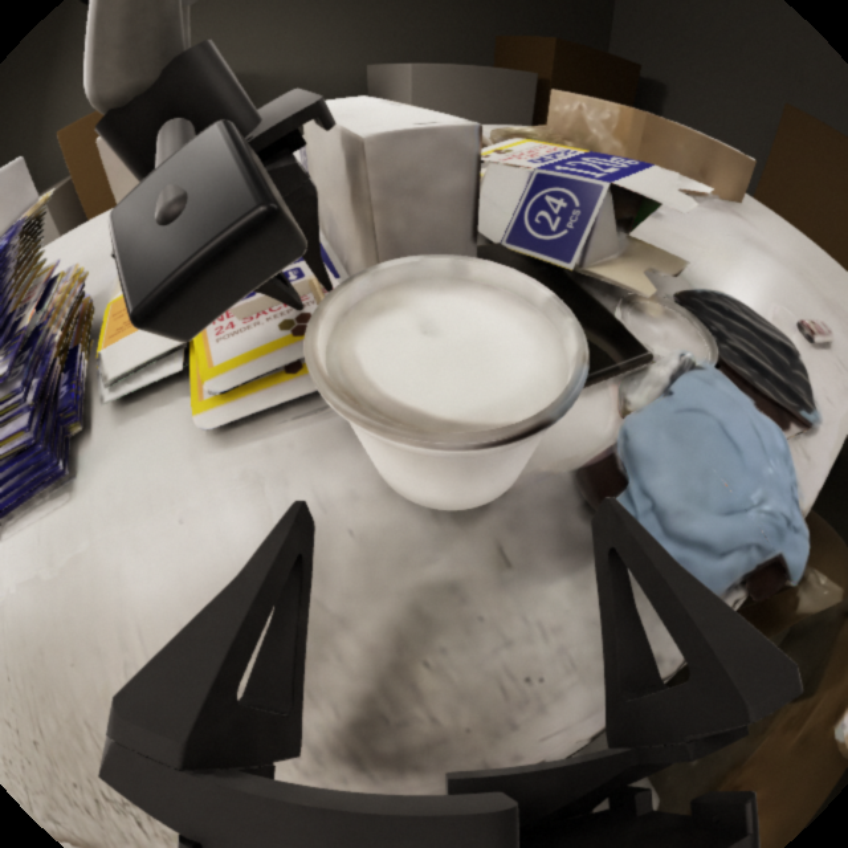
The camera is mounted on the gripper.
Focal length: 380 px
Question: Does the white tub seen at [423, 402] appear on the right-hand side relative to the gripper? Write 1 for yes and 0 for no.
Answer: 0

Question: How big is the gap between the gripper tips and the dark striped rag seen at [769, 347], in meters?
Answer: 0.327

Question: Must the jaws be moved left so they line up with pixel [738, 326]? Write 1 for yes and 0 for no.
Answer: 0

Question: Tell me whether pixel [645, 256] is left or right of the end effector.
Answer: right

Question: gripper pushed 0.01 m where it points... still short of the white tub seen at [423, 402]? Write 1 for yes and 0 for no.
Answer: 1

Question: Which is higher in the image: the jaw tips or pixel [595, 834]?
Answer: the jaw tips

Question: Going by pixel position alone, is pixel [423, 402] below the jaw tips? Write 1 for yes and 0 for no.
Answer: 0

